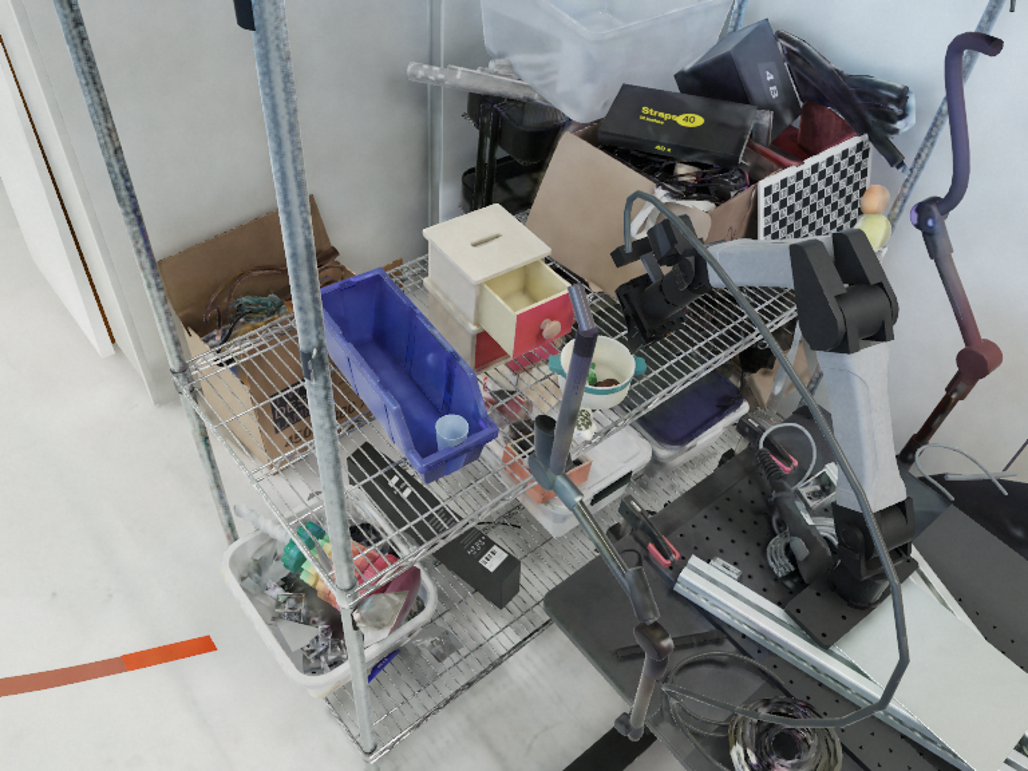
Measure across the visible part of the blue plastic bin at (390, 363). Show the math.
Real size ~ 36.8 cm
Edges: (338, 281), (473, 460)
Size in the image = sqrt((473 - 338)**2 + (460 - 281)**2) = 224 px
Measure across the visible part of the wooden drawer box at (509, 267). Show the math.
Real size ~ 18.1 cm
Edges: (457, 318), (539, 239)
Size in the image = sqrt((539 - 457)**2 + (318 - 239)**2) = 114 px
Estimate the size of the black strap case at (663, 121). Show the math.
Real size ~ 26.5 cm
Edges: (607, 111), (748, 138)
Size in the image = sqrt((748 - 607)**2 + (138 - 111)**2) = 144 px
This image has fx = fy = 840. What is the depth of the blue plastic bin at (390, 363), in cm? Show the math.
Depth = focal length * real size / size in the image = 840 * 36.8 / 224 = 138.0 cm
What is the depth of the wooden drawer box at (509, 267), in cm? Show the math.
Depth = focal length * real size / size in the image = 840 * 18.1 / 114 = 133.4 cm
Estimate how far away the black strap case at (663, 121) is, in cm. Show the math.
Depth = focal length * real size / size in the image = 840 * 26.5 / 144 = 154.6 cm
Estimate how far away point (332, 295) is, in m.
1.356
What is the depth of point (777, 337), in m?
2.185
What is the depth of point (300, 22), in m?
1.857
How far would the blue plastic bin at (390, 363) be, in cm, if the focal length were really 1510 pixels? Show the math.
Depth = focal length * real size / size in the image = 1510 * 36.8 / 224 = 248.1 cm
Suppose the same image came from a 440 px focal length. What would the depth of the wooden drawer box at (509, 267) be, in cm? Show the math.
Depth = focal length * real size / size in the image = 440 * 18.1 / 114 = 69.9 cm
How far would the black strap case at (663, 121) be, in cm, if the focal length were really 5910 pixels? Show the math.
Depth = focal length * real size / size in the image = 5910 * 26.5 / 144 = 1087.6 cm
